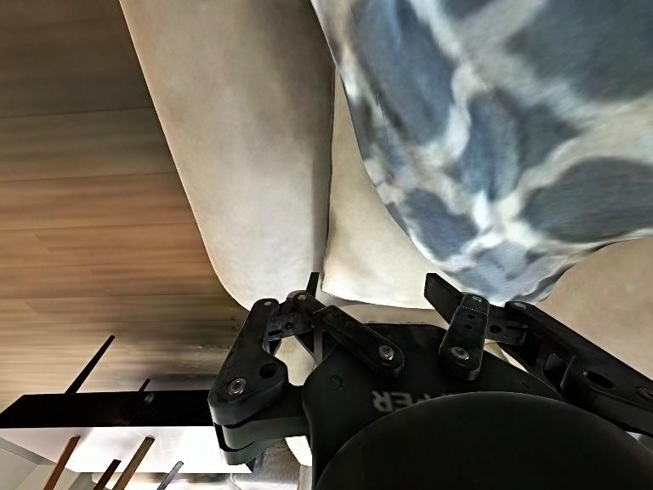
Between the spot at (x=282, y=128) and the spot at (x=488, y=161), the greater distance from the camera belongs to the spot at (x=282, y=128).
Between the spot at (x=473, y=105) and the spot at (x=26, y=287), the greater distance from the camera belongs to the spot at (x=26, y=287).
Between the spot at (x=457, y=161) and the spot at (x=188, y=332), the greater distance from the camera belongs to the spot at (x=188, y=332).
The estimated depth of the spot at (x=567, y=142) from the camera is 13.0 centimeters.
